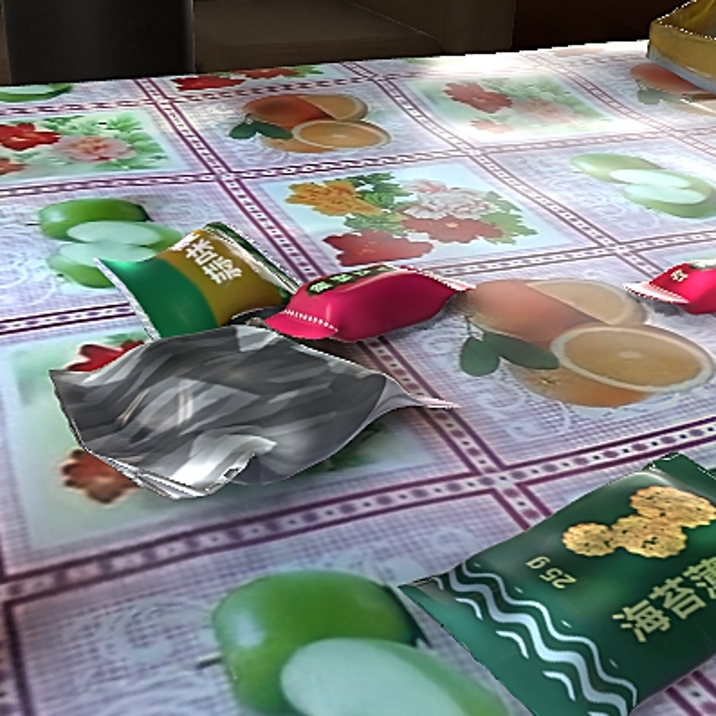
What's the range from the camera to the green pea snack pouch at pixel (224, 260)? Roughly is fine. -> Estimated at 33 cm.
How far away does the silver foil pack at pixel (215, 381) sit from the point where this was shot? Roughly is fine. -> I'd say 26 cm.
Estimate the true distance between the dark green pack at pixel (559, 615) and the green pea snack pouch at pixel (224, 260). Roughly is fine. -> Best guess: 17 cm.
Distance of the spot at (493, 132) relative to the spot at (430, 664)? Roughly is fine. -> It comes to 38 cm.
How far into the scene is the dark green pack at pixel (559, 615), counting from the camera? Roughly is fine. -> Its depth is about 21 cm.
